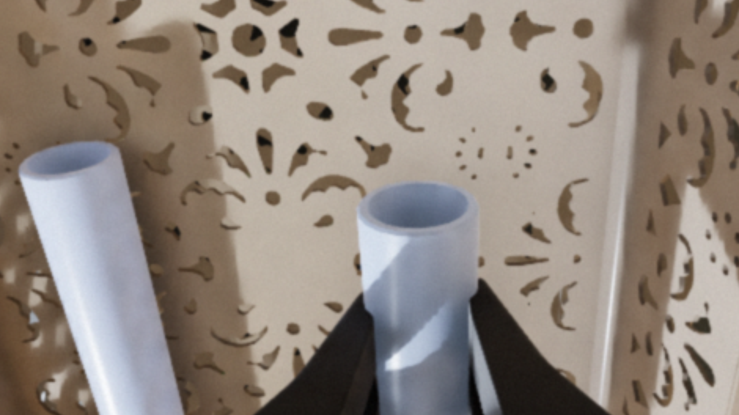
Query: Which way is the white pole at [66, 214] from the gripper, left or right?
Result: left
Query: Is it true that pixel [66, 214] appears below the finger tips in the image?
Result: no
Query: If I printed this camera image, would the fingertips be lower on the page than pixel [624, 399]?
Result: no
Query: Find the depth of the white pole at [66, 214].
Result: 131 mm
